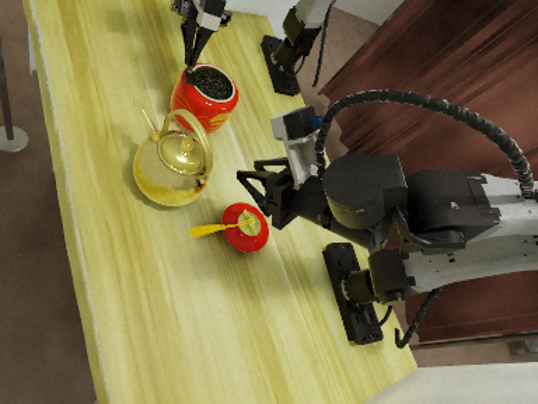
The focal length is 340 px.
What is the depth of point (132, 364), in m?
0.475
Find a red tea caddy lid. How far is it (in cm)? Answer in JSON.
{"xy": [245, 227], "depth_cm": 62.3}
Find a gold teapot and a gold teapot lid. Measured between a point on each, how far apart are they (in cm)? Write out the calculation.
Gold teapot: at (150, 171), depth ≈ 52.9 cm
Gold teapot lid: at (180, 147), depth ≈ 53.0 cm
Gap across the image ≈ 6.0 cm
Depth gap = 53.0 - 52.9 = 0.1 cm
Distance = √(gap across the image² + depth gap²) = √(6.0² + 0.1²) = 6.0 cm
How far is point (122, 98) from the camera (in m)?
0.671
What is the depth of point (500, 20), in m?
1.391
